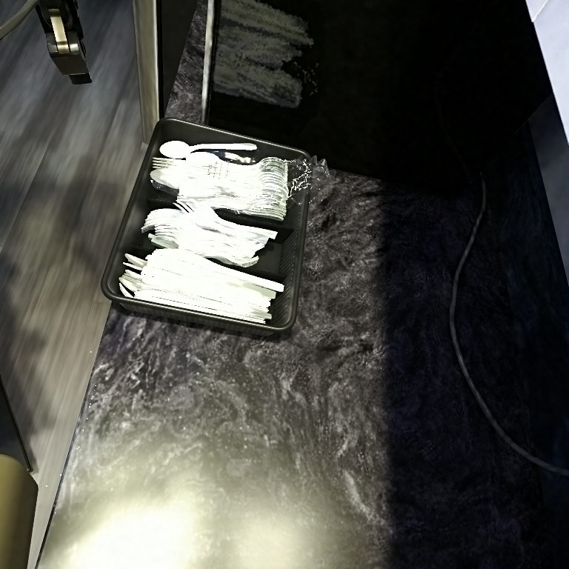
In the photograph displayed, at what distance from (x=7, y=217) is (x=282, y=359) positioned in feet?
4.168

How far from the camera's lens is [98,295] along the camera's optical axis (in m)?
1.420

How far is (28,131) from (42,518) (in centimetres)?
127.8

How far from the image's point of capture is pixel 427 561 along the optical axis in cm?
54.9

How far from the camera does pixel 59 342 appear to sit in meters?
1.331

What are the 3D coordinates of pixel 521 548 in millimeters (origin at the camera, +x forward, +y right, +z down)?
(580, 302, 337)

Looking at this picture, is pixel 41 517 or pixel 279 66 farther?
pixel 41 517

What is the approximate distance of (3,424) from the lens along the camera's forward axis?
112.0cm

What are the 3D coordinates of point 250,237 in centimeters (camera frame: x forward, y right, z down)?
(63.0, -4.8, -6.5)

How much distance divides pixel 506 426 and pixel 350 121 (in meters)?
0.505

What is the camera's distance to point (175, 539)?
502mm

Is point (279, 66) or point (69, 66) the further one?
point (279, 66)

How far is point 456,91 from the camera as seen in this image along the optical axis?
632 mm

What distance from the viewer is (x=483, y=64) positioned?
23.32 inches

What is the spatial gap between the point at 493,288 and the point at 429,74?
36.0 centimetres

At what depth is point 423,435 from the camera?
0.619 m

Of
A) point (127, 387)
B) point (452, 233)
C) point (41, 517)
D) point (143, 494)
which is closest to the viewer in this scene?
point (143, 494)
